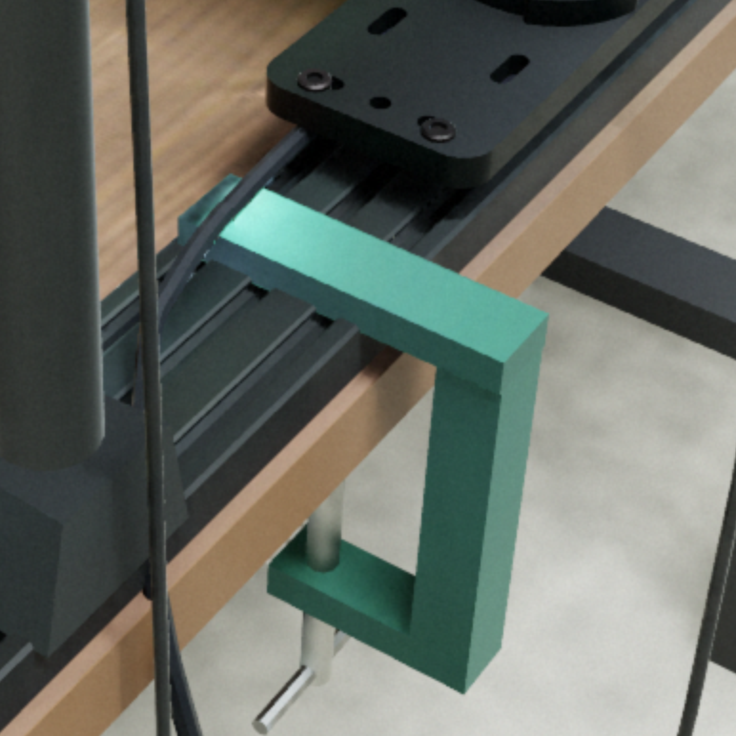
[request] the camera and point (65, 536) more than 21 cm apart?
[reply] yes
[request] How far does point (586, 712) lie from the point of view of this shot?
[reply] about 147.9 cm
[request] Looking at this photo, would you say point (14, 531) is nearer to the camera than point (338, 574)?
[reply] yes
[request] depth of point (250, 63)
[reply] about 70.1 cm
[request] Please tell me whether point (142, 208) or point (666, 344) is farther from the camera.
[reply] point (666, 344)
